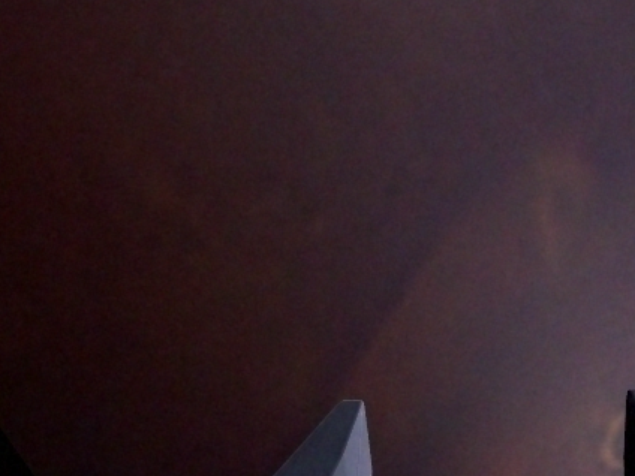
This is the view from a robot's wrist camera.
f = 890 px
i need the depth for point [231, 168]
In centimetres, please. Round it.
20 centimeters
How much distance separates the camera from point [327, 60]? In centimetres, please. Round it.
19 centimeters
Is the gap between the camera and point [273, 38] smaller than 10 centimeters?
no
